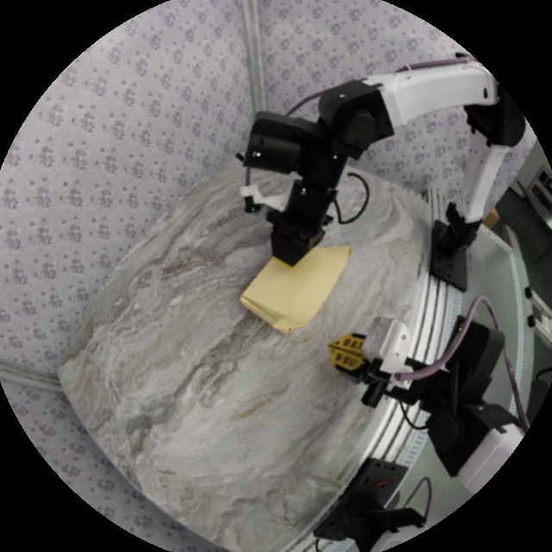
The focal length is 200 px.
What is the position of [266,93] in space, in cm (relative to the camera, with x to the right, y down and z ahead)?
(-3.5, -71.4, 57.2)

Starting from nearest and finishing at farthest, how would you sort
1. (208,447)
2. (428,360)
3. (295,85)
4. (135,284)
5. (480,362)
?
(480,362), (208,447), (428,360), (135,284), (295,85)

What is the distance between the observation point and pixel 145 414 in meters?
0.280

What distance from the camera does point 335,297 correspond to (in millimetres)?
386

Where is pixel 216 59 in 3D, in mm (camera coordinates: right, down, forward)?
(-188, -679, 358)

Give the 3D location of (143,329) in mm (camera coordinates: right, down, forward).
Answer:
(-287, 117, 367)

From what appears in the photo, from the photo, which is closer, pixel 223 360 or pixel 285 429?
pixel 285 429

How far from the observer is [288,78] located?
483mm

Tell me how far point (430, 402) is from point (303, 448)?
22.2 centimetres

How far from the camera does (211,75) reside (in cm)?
39.3

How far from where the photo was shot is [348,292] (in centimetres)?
38.9

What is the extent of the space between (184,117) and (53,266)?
53.5cm

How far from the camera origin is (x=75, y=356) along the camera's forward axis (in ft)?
1.068

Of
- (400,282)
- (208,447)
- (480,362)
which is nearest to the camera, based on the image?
(480,362)

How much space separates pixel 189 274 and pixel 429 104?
0.509 m

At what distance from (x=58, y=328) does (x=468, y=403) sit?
32.64 inches

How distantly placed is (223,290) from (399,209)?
0.532 m

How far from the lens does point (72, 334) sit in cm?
36.3

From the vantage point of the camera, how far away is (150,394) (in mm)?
301

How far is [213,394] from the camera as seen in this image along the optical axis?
12.10 inches

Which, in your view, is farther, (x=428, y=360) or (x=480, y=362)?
(x=428, y=360)

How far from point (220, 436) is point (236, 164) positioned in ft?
2.520
